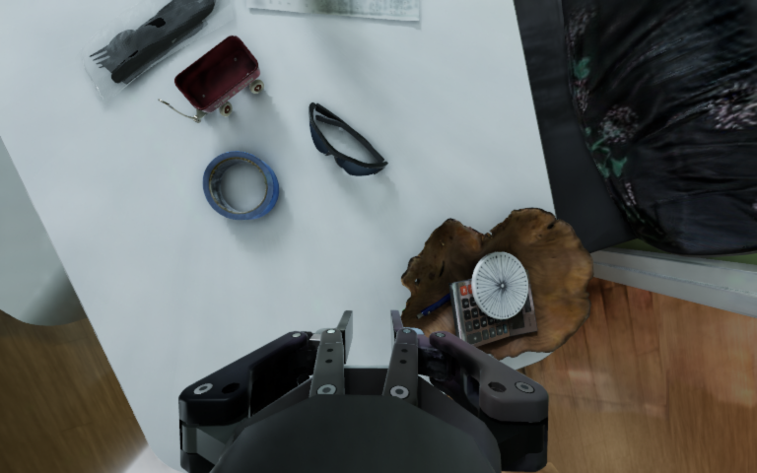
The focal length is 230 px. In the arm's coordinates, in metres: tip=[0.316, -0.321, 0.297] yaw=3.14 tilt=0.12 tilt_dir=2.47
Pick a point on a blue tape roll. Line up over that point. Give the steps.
Blue tape roll: pixel (221, 206)
Spot straight below the gripper: (363, 265)
Gap right in the picture ≈ -0.199 m
Gap up in the picture ≈ 0.096 m
Picture right, in the arm's axes = (cos(yaw), sin(yaw)) = (cos(3.14), sin(3.14)) = (-1.000, 0.002)
Picture up, in the arm's axes = (-sin(yaw), cos(yaw)) = (-0.002, -1.000)
Move = gap right * picture right + gap up * picture up = -0.199 * (-1.000, 0.002) + 0.096 * (-0.002, -1.000) = (0.199, -0.096) m
Target = tip + move = (0.316, -0.321) + (0.199, -0.096) = (0.515, -0.417) m
Length of the move = sqrt(0.199^2 + (-0.096)^2) = 0.221 m
Already lined up (within 0.02 m)? 0.221 >= 0.02, so no
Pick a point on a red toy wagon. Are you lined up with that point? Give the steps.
Red toy wagon: pixel (220, 82)
Spot straight below the gripper: (363, 265)
Gap right in the picture ≈ -0.189 m
Gap up in the picture ≈ 0.260 m
Picture right, in the arm's axes = (cos(yaw), sin(yaw)) = (cos(3.14), sin(3.14)) = (-1.000, 0.002)
Picture up, in the arm's axes = (-sin(yaw), cos(yaw)) = (-0.002, -1.000)
Move = gap right * picture right + gap up * picture up = -0.189 * (-1.000, 0.002) + 0.260 * (-0.002, -1.000) = (0.188, -0.260) m
Target = tip + move = (0.316, -0.321) + (0.188, -0.260) = (0.504, -0.581) m
Length of the move = sqrt(0.188^2 + (-0.260)^2) = 0.321 m
Lined up (within 0.02 m)? 0.321 >= 0.02, so no
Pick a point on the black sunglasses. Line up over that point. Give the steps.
Black sunglasses: pixel (342, 159)
Spot straight below the gripper: (363, 265)
Gap right in the picture ≈ -0.029 m
Gap up in the picture ≈ 0.161 m
Picture right, in the arm's axes = (cos(yaw), sin(yaw)) = (cos(3.14), sin(3.14)) = (-1.000, 0.002)
Picture up, in the arm's axes = (-sin(yaw), cos(yaw)) = (-0.002, -1.000)
Move = gap right * picture right + gap up * picture up = -0.029 * (-1.000, 0.002) + 0.161 * (-0.002, -1.000) = (0.029, -0.161) m
Target = tip + move = (0.316, -0.321) + (0.029, -0.161) = (0.345, -0.482) m
Length of the move = sqrt(0.029^2 + (-0.161)^2) = 0.164 m
Already lined up (within 0.02 m)? 0.164 >= 0.02, so no
